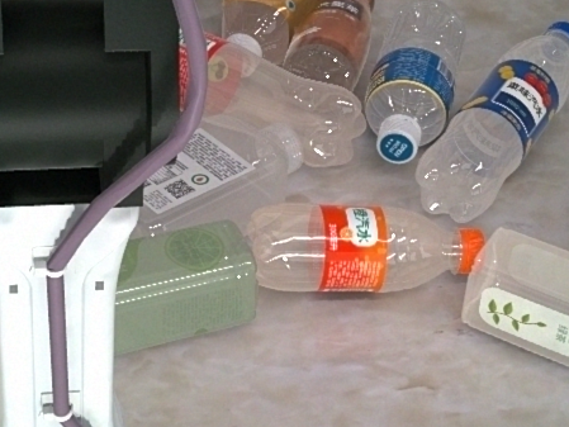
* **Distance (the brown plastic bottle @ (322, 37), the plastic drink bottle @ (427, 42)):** 0.08 metres.
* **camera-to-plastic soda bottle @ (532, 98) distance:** 1.21 metres.
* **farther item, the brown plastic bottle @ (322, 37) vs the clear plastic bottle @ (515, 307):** The brown plastic bottle.
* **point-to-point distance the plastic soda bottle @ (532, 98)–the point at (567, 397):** 0.26 metres.
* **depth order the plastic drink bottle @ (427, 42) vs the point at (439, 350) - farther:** The plastic drink bottle @ (427, 42).
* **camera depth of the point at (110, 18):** 0.57 metres.
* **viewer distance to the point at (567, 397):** 1.04 metres.
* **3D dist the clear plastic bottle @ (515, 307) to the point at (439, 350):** 0.06 metres.
